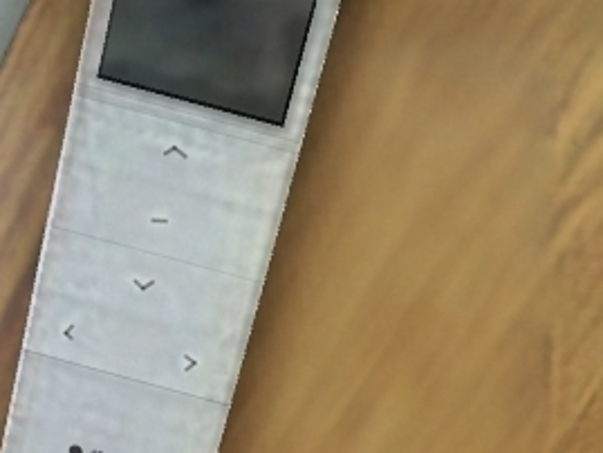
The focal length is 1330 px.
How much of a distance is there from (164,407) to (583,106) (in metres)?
0.099

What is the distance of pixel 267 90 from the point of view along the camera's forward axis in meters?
0.238

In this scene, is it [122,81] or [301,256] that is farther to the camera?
[301,256]

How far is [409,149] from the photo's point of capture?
0.255 metres

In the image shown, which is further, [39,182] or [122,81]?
[39,182]

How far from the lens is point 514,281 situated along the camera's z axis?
0.865 ft

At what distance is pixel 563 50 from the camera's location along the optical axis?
9.70 inches

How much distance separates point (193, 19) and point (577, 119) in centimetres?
7.5

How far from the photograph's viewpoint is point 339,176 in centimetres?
25.8

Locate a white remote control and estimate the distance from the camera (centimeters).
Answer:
(124, 243), 25.0 centimeters

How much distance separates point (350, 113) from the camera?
254mm

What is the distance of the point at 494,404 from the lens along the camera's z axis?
274 millimetres

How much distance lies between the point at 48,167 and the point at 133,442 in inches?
2.27

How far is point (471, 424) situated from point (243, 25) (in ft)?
0.322

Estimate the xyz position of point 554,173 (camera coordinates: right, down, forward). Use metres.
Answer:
(0.048, -0.010, 0.255)

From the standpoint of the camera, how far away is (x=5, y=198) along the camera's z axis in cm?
26.5

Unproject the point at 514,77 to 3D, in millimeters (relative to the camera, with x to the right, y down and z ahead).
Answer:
(40, -28, 249)
